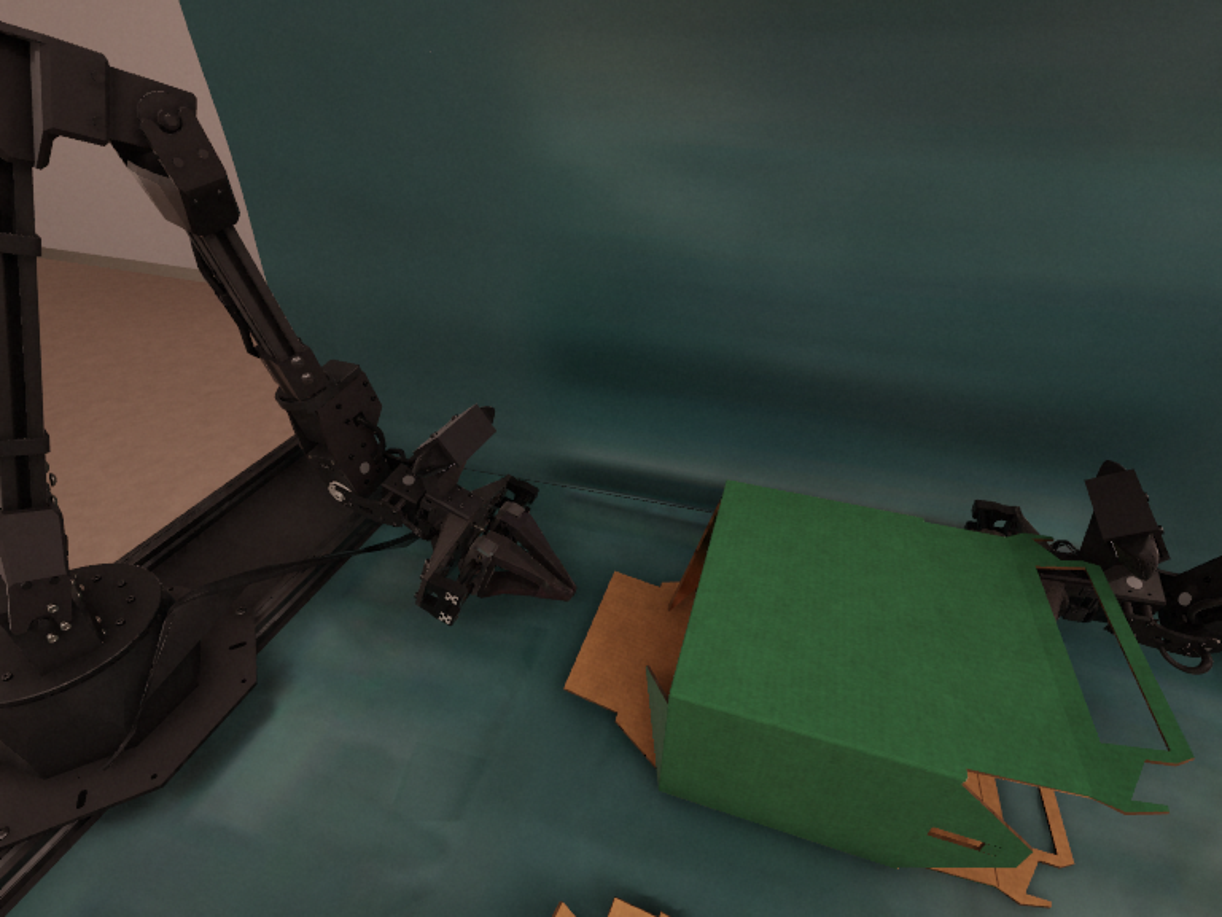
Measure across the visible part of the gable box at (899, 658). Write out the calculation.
Physical size ~ 24.5 cm
Opposite edges: (838, 849), (942, 525)
Size in pixels = sqrt((942 - 838)**2 + (849 - 525)**2) = 340 px
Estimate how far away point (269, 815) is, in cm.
41.2
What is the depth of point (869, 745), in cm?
33.0
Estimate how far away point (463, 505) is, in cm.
51.6
